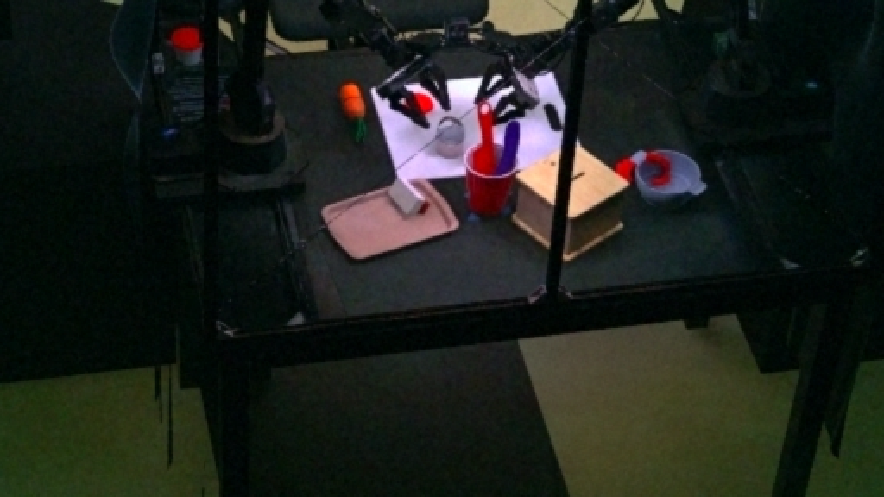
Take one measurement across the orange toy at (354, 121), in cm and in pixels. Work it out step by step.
Physical size ≈ 8.2 cm
Opposite edges: (353, 98), (356, 139)
Size in the image = sqrt((356 - 353)^2 + (139 - 98)^2) = 41 px
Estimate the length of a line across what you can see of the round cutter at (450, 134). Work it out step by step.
Physical size ≈ 8.2 cm
Opposite edges: (450, 116), (450, 158)
Size in the image = 158 - 116 = 42 px
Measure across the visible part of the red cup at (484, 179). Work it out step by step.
Physical size ≈ 8.2 cm
Opposite edges: (466, 176), (510, 184)
Size in the image = sqrt((510 - 466)^2 + (184 - 176)^2) = 45 px
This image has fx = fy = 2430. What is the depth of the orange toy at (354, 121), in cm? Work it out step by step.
Depth = focal length * physical size / size in the image = 2430 * 8.2 / 41 = 486.0 cm
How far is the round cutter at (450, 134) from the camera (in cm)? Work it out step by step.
Depth = focal length * physical size / size in the image = 2430 * 8.2 / 42 = 474.4 cm
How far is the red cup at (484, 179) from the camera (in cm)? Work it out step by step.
Depth = focal length * physical size / size in the image = 2430 * 8.2 / 45 = 442.8 cm
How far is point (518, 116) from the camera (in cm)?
447.1
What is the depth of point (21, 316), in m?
4.999
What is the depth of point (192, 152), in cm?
440.6
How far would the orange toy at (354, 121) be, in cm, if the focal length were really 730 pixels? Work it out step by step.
Depth = focal length * physical size / size in the image = 730 * 8.2 / 41 = 146.0 cm
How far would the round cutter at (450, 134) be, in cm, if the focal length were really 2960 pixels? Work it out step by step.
Depth = focal length * physical size / size in the image = 2960 * 8.2 / 42 = 577.9 cm
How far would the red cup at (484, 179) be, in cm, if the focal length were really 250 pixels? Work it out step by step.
Depth = focal length * physical size / size in the image = 250 * 8.2 / 45 = 45.6 cm
